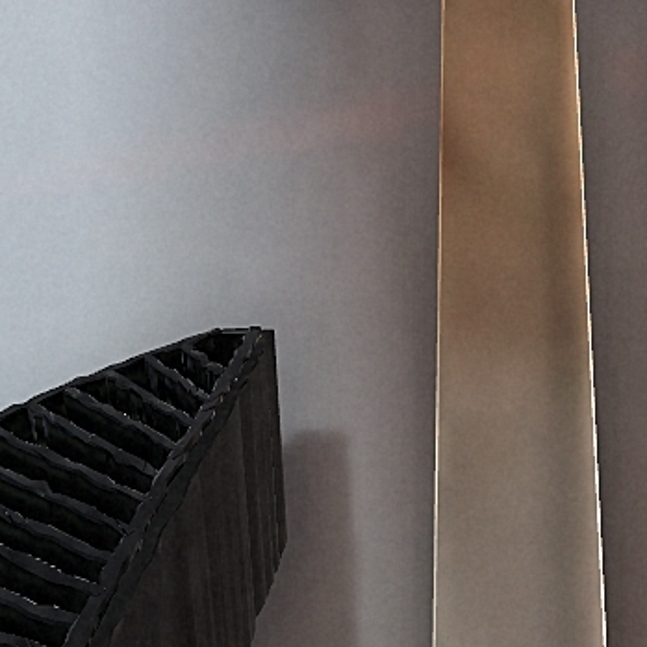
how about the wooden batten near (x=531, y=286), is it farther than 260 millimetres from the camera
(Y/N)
N
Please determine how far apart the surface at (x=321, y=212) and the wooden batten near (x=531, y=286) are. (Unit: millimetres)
37
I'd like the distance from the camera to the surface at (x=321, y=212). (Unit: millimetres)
143
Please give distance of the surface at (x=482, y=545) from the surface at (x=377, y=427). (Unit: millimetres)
28
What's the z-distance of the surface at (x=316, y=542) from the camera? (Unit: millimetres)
129
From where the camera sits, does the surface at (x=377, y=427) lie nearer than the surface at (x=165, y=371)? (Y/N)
N
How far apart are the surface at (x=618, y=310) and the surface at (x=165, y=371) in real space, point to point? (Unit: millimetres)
63
